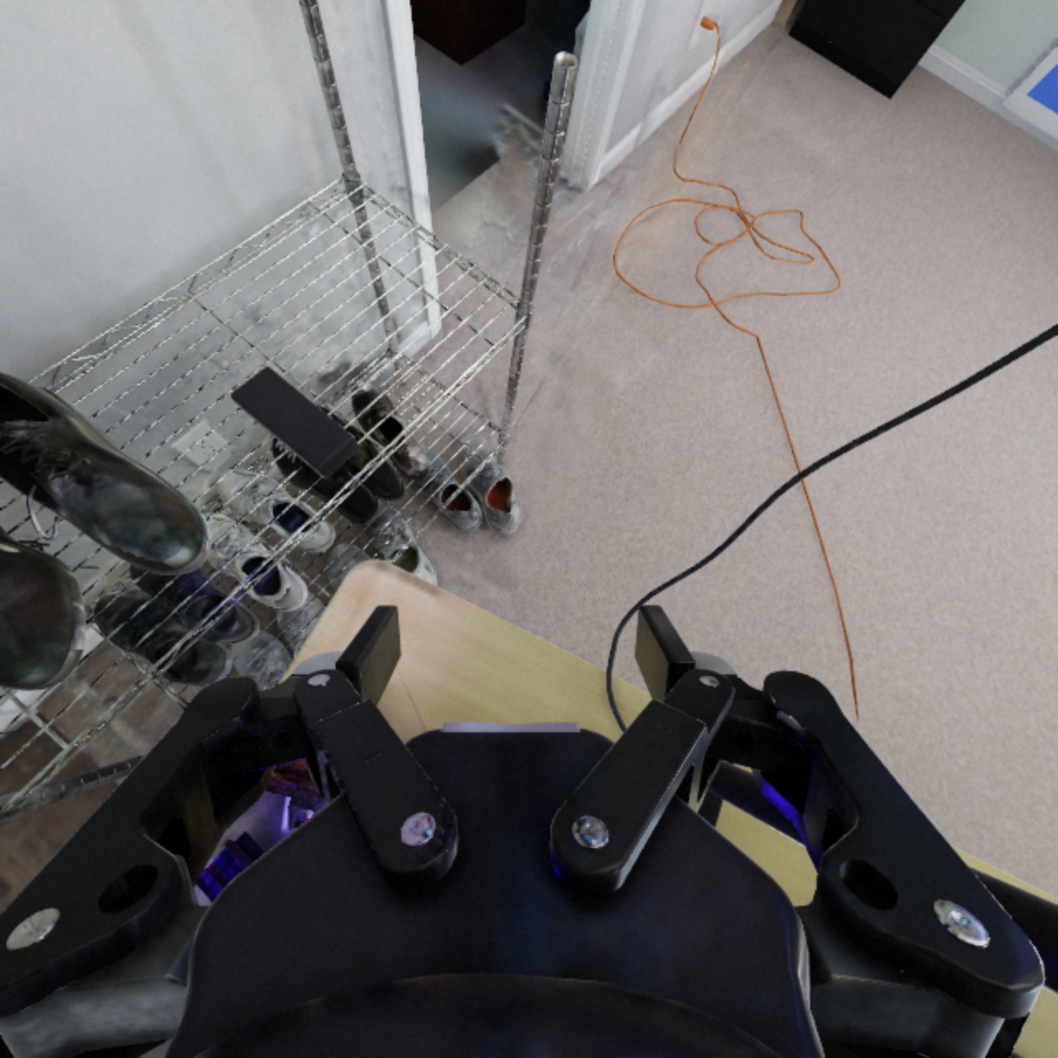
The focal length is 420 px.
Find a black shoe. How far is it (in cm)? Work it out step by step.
Position in the image: (156, 531)
Opposite edges: (45, 538), (118, 446)
Span in pixels = √((118 - 45)² + (538 - 446)²) = 117 px
Real span ≈ 12.9 cm
Distance from the camera = focal length · real span / span in pixels = 420 · 12.9 / 117 = 46.3 cm
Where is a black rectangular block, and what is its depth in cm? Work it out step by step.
Position in the image: (270, 404)
Opposite edges: (248, 380), (345, 462)
Span in pixels = √((345 - 248)² + (462 - 380)²) = 127 px
Real span ≈ 16.2 cm
Distance from the camera = focal length · real span / span in pixels = 420 · 16.2 / 127 = 53.6 cm
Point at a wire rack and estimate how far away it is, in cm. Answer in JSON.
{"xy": [308, 7], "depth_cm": 51.3}
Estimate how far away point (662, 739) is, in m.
0.081
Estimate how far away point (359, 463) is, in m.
0.989
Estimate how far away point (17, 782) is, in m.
0.893
